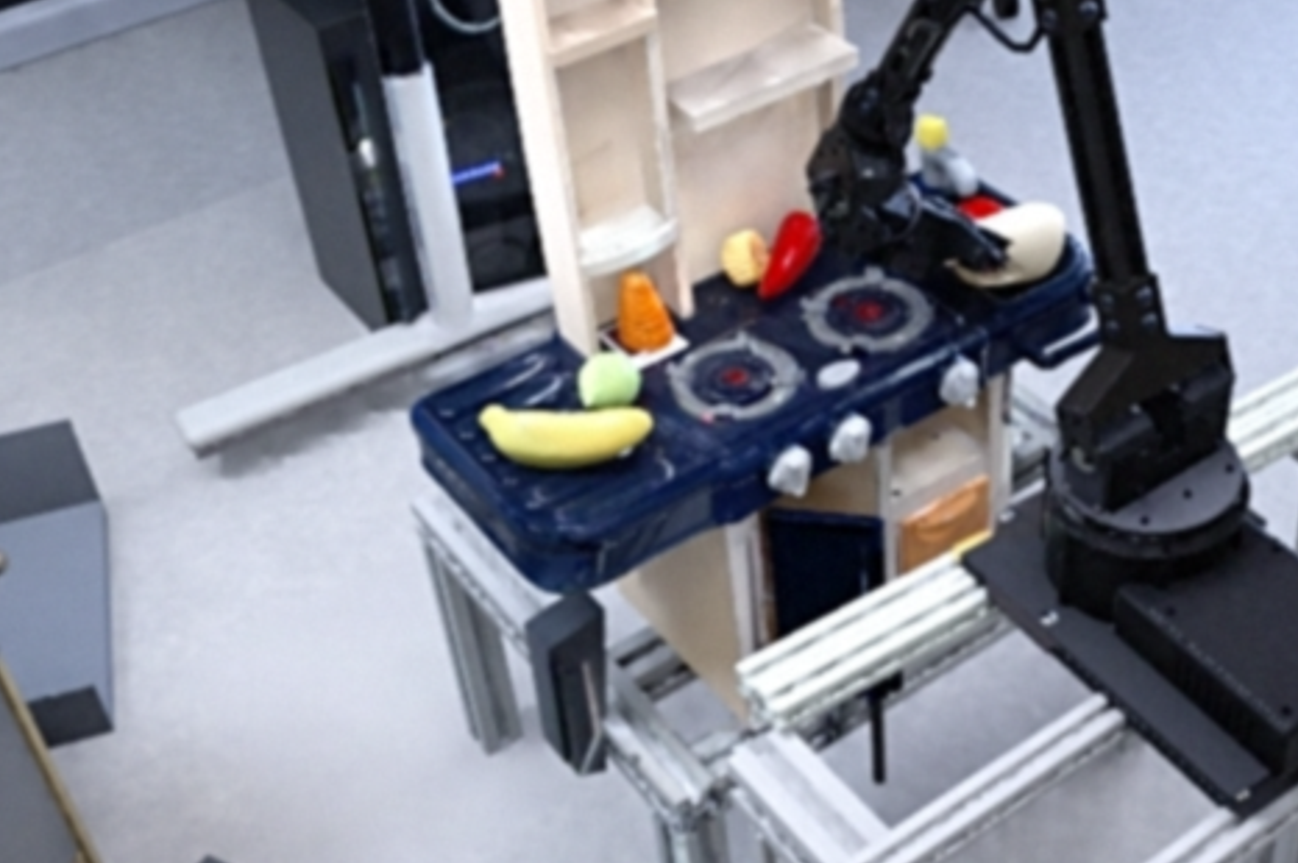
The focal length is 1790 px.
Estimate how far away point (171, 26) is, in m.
2.792
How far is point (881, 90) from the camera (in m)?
0.972
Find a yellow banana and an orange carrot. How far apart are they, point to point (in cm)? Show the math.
Yellow banana: at (577, 432), depth ≈ 107.3 cm
Orange carrot: at (644, 327), depth ≈ 117.2 cm
Gap in the image plane ≈ 7.3 cm
Depth gap = 117.2 - 107.3 = 9.9 cm
Straight-line distance = √(gap in the image plane² + depth gap²) = √(7.3² + 9.9²) = 12.3 cm
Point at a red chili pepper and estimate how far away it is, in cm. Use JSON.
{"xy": [786, 246], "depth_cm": 122.4}
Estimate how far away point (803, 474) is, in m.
1.097
